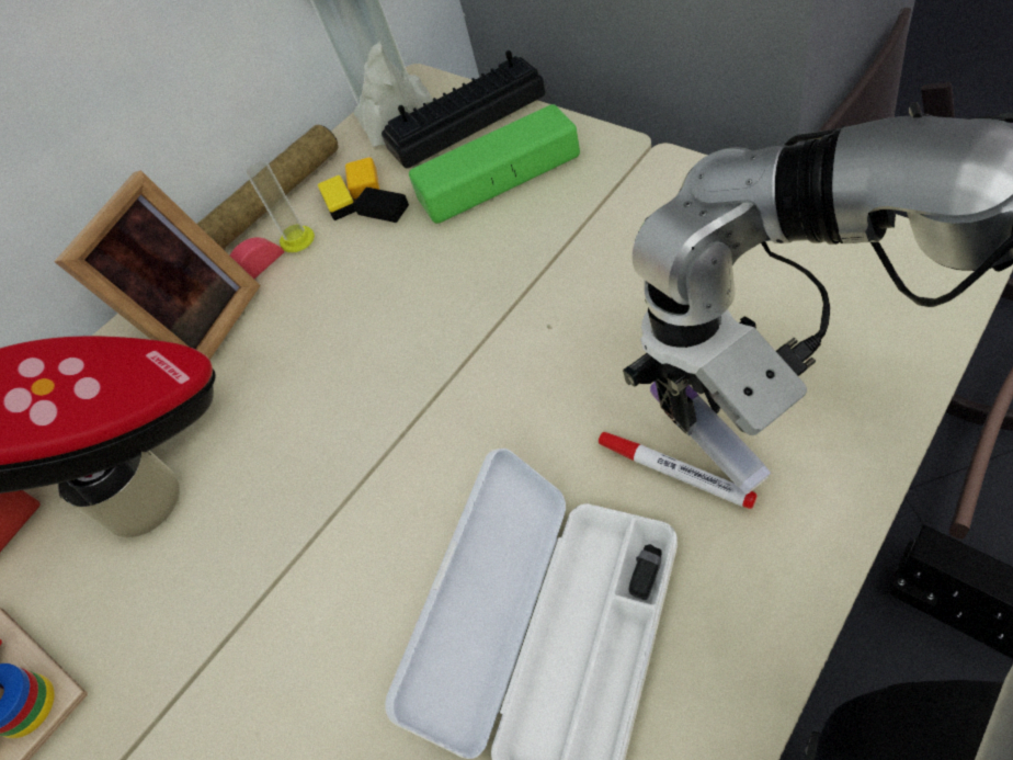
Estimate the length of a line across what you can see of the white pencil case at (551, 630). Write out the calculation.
Real size ≈ 16.1 cm
Edge pixels: (433, 582), (646, 670)
Apparent size = √((646 − 433)² + (670 − 582)²) = 230 px
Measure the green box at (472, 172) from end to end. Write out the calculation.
Real size ≈ 19.3 cm
Edge pixels: (417, 200), (574, 124)
Apparent size = √((574 − 417)² + (200 − 124)²) = 174 px
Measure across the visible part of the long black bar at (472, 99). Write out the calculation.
Real size ≈ 20.4 cm
Edge pixels: (386, 146), (534, 67)
Apparent size = √((534 − 386)² + (146 − 67)²) = 168 px
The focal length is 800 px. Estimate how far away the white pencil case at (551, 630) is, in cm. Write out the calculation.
Depth = focal length × real size ÷ apparent size = 800 × 16.1 ÷ 230 = 56.0 cm
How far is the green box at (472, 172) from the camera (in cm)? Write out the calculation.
Depth = focal length × real size ÷ apparent size = 800 × 19.3 ÷ 174 = 88.7 cm
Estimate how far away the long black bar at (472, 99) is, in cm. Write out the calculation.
Depth = focal length × real size ÷ apparent size = 800 × 20.4 ÷ 168 = 97.1 cm
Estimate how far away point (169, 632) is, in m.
0.65
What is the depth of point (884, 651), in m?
1.27
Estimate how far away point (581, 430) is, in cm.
70.6
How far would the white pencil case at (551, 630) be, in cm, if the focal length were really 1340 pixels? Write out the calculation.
Depth = focal length × real size ÷ apparent size = 1340 × 16.1 ÷ 230 = 93.8 cm
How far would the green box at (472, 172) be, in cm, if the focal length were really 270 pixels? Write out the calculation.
Depth = focal length × real size ÷ apparent size = 270 × 19.3 ÷ 174 = 29.9 cm
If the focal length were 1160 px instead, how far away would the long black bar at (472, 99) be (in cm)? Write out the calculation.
Depth = focal length × real size ÷ apparent size = 1160 × 20.4 ÷ 168 = 140.9 cm
